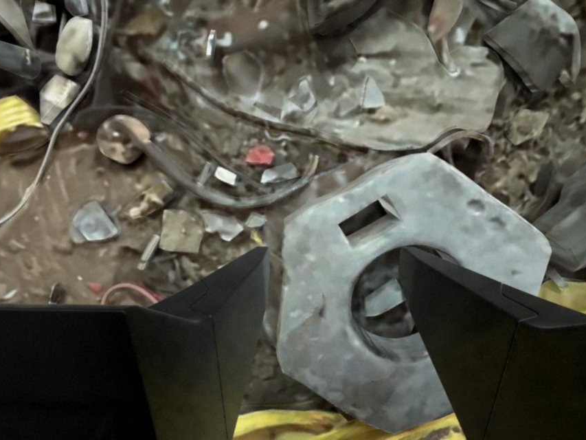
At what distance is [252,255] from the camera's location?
95 millimetres

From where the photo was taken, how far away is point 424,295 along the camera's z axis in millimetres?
87

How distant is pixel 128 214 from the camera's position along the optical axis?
0.702 ft

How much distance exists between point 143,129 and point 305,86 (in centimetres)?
11.2

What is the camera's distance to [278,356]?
0.193 meters

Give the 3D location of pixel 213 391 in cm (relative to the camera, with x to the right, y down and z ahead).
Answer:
(-1.5, 3.3, 5.9)

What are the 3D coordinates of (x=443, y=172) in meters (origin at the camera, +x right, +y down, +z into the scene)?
(0.084, -0.027, 0.176)

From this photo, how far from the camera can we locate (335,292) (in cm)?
18.7

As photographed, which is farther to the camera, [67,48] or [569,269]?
[569,269]

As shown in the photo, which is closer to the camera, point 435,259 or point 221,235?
point 435,259

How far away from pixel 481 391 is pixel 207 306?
0.194ft

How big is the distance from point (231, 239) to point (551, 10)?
0.821 feet

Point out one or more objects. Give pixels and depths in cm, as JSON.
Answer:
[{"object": "cream chunk", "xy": [79, 45], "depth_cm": 19.5}, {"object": "yellow ribbed block", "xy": [12, 126], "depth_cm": 19.9}, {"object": "dark grey curved plate", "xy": [549, 58], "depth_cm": 20.0}]

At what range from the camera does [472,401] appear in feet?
0.225

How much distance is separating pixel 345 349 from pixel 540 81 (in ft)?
0.700

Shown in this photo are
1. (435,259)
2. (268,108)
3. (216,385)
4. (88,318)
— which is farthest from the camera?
(268,108)

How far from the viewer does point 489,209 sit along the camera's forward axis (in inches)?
7.06

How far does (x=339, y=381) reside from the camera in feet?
0.647
